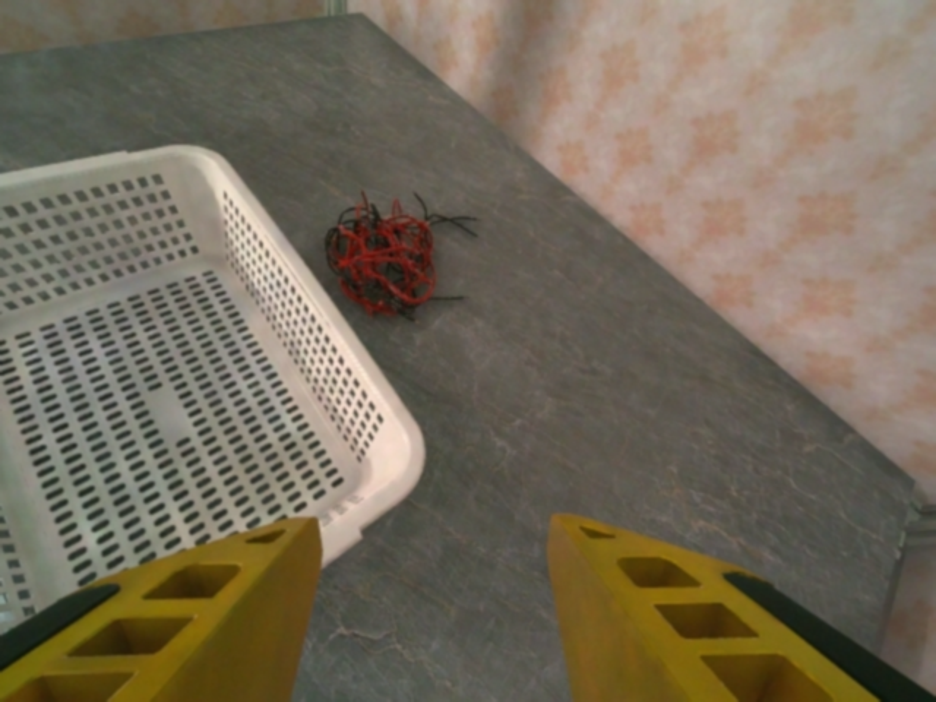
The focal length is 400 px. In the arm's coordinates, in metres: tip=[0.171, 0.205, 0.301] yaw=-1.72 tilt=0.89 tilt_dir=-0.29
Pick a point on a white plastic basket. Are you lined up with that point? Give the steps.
White plastic basket: at (208, 185)
Going straight down, the gripper lands at: (387, 565)
Gap right in the image ≈ -0.184 m
Gap up in the image ≈ 0.294 m
Image right, in the arm's axes = (cos(yaw), sin(yaw)) = (cos(-1.72), sin(-1.72)) = (-0.149, -0.989)
Image up, in the arm's axes = (-sin(yaw), cos(yaw)) = (0.989, -0.149)
Move = gap right × image right + gap up × image up = -0.184 × (-0.149, -0.989) + 0.294 × (0.989, -0.149) = (0.318, 0.138) m
Goal = tip + move = (0.171, 0.205) + (0.318, 0.138) = (0.489, 0.343) m
Distance to move = √(0.318² + 0.138²) = 0.347 m
Lined up (within 0.02 m)? 0.347 ≥ 0.02, so no
